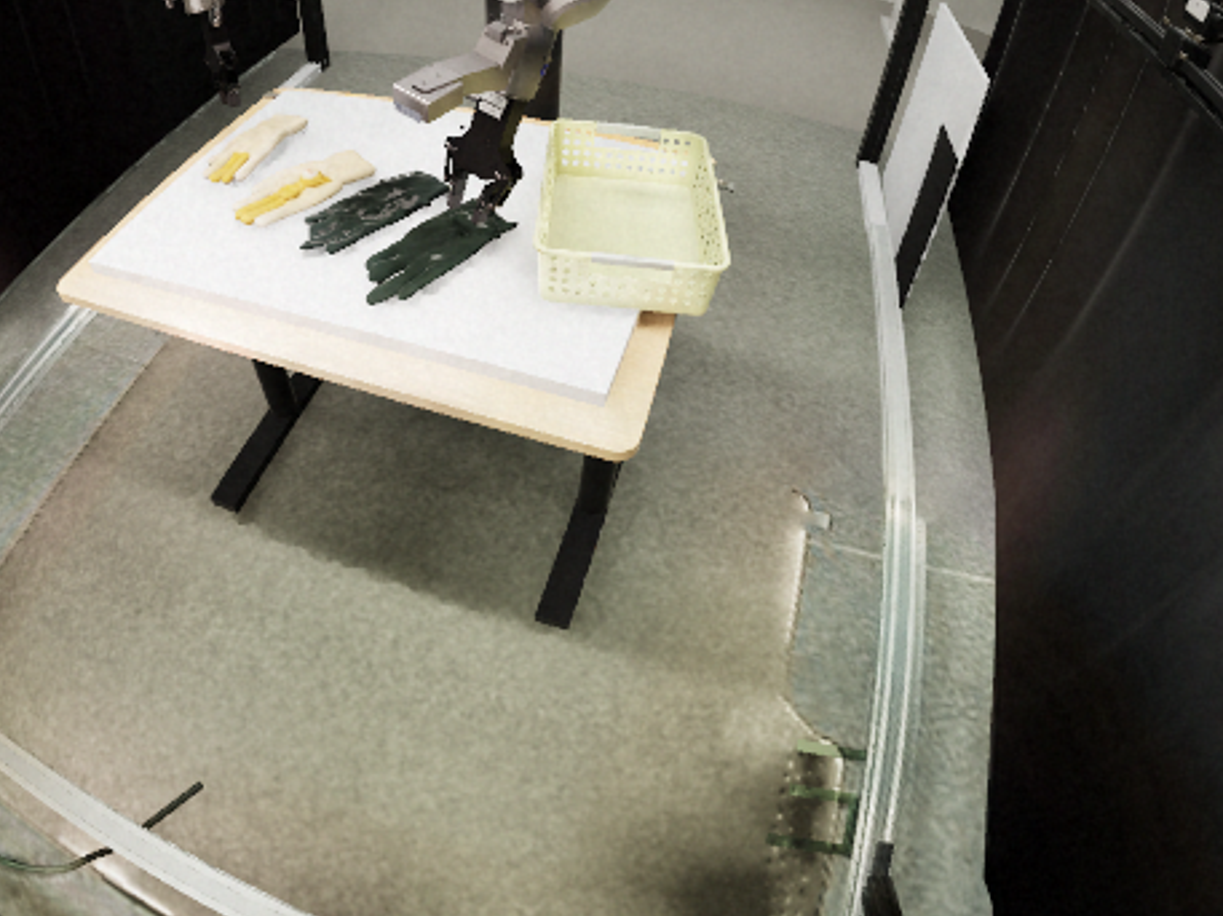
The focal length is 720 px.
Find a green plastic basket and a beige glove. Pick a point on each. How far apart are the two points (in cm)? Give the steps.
Green plastic basket: pixel (616, 237), depth ~ 86.8 cm
Beige glove: pixel (255, 210), depth ~ 87.8 cm
Difference in the image plane ~ 46.7 cm
Depth difference = 87.8 - 86.8 = 1.0 cm
Distance = sqrt(difference in the image plane**2 + depth difference**2) = sqrt(46.7**2 + 1.0**2) = 46.7 cm
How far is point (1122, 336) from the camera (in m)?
0.780
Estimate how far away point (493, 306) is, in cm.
78.5
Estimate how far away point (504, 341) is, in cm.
75.1
